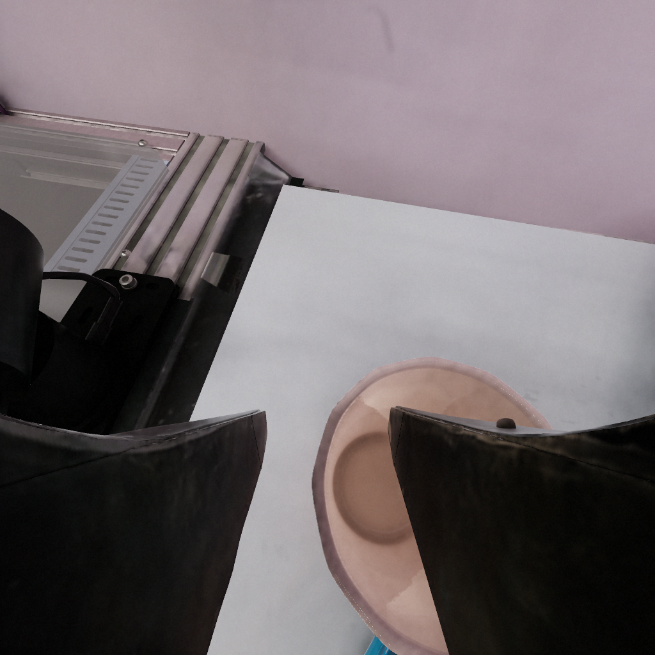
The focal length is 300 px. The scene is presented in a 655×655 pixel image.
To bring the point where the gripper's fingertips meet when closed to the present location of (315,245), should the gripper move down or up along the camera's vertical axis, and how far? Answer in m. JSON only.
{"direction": "up", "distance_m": 0.103}

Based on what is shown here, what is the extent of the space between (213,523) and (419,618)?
0.251ft

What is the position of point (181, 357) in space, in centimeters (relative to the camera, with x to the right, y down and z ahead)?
(-11.2, 2.3, 22.7)

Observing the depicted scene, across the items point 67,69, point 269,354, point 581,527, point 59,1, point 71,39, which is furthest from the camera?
point 67,69

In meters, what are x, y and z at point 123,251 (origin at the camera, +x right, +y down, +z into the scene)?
(-0.181, -0.068, 0.265)

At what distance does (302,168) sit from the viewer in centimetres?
37.1

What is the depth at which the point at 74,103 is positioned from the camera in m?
0.35

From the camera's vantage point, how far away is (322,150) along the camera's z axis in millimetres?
347

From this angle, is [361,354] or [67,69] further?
[67,69]

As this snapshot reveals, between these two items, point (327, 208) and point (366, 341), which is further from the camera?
point (327, 208)

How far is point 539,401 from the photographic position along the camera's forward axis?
8.67 inches

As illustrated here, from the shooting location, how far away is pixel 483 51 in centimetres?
25.0

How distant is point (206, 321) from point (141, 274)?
0.218 ft

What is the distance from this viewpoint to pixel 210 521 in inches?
2.39

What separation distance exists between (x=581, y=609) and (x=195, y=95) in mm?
432

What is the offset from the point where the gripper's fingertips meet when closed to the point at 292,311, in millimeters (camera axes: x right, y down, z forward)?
(-28, -39, 144)

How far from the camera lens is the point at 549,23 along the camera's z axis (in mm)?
230

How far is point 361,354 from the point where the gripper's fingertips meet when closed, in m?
0.13

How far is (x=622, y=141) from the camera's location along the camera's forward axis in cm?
28.9

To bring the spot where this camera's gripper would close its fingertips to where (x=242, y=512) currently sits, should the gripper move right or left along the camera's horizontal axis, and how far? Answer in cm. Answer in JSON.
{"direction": "left", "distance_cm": 2.2}

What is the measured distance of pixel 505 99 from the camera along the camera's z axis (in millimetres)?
276

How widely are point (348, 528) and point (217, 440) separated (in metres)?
0.14

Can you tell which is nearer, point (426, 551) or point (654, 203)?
point (426, 551)

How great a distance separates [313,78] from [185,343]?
0.28 metres

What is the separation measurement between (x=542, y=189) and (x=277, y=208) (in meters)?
0.30

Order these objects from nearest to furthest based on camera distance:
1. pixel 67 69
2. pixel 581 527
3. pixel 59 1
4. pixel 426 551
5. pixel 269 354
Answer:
pixel 581 527 → pixel 426 551 → pixel 269 354 → pixel 59 1 → pixel 67 69

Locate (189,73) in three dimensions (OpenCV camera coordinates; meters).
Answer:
(-0.139, -0.256, 0.301)
